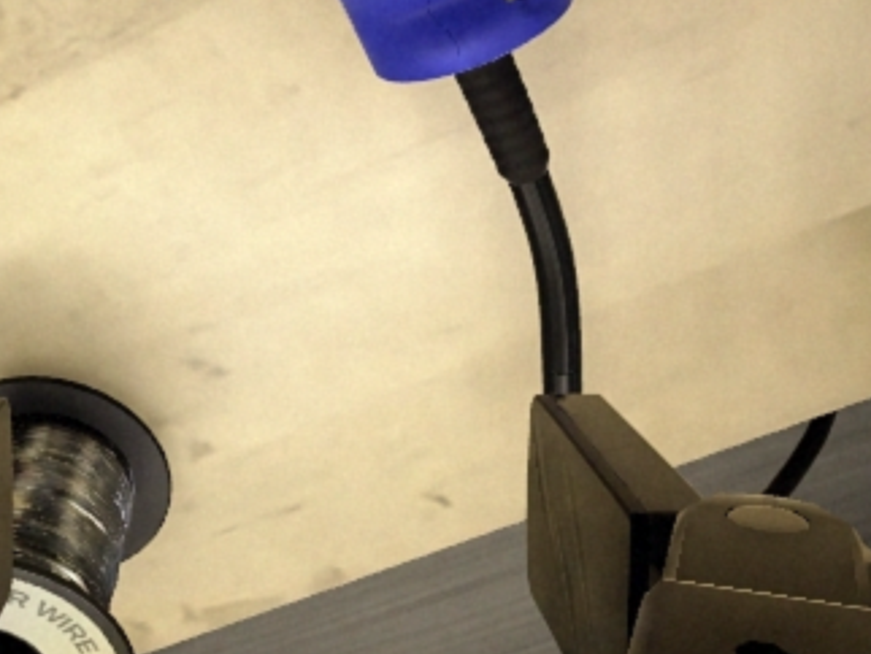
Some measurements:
Prompt: Does the end effector need a leftward or rightward shift to align with pixel (653, 406)? Answer in a sentence.
Response: With respect to the fingers, pixel (653, 406) is located on the right.

Prompt: Break down the path from the hand to pixel (282, 68) into its three gripper-frame parts. Answer in a sentence.
Response: The gripper-frame move from the fingertips to pixel (282, 68) is 2mm to the right, 45mm up and 101mm forward.

Prompt: How far forward is pixel (653, 406), measured from the fingertips along where the gripper points? Answer in a sentence.
Response: For the fingertips to be even with pixel (653, 406), the arm must advance 124mm.

